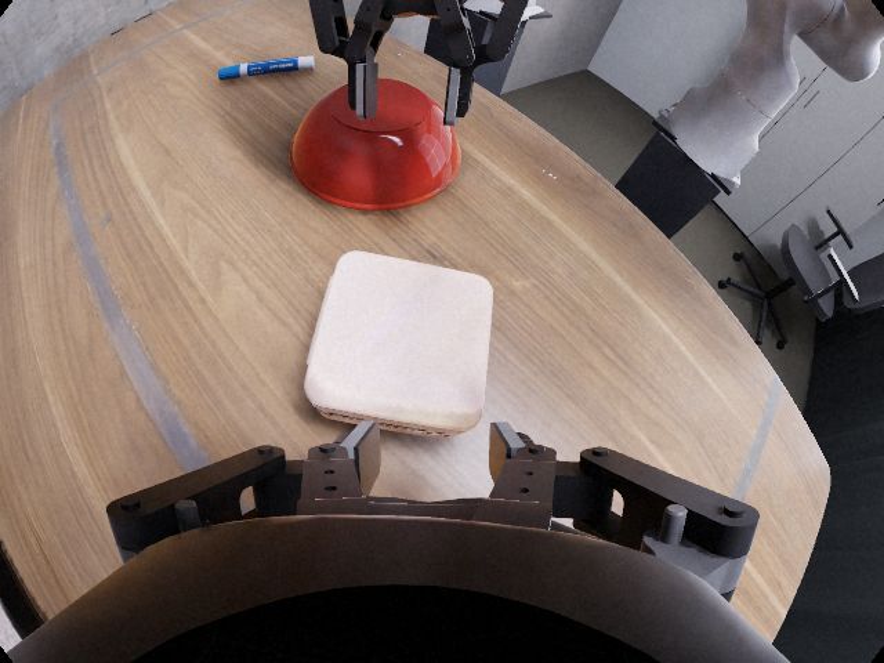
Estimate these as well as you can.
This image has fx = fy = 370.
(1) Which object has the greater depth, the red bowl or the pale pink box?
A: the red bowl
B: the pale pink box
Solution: A: the red bowl
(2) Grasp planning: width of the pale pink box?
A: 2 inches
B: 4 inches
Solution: B: 4 inches
